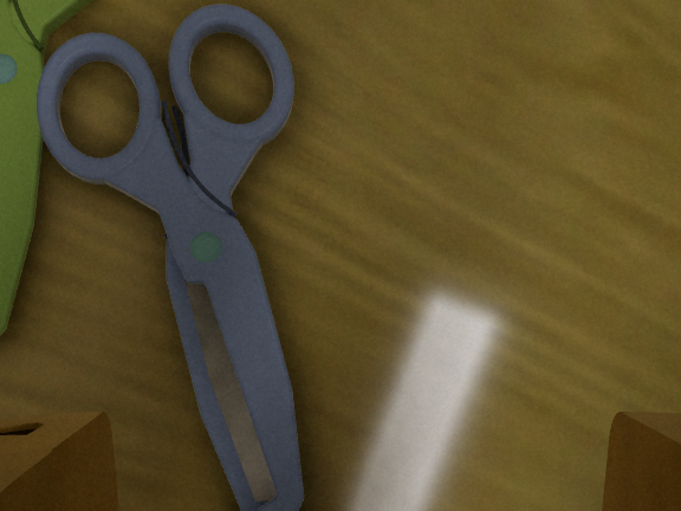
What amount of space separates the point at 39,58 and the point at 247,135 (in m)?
0.054

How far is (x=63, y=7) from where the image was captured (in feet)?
0.835

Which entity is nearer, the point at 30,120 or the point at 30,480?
the point at 30,480

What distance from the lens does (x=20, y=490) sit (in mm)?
67

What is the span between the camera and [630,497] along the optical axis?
91 millimetres

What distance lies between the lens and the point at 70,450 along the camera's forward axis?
81 millimetres

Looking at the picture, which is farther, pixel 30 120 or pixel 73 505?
pixel 30 120

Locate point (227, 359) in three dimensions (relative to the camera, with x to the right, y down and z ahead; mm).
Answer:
(-27, 25, 246)

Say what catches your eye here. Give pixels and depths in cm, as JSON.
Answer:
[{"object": "blue scissors", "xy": [195, 254], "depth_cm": 24.7}]

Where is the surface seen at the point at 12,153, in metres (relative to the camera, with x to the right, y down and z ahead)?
(-0.079, -0.025, 0.248)

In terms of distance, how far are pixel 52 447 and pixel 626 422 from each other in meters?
0.050

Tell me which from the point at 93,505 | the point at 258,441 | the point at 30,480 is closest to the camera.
the point at 30,480

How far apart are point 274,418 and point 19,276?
0.070 metres

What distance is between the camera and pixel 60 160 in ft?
0.813

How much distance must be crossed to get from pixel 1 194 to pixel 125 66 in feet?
0.142

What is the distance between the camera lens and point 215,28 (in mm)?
260

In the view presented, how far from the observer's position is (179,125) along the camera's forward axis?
0.846 feet

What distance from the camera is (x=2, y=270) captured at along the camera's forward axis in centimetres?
24.3
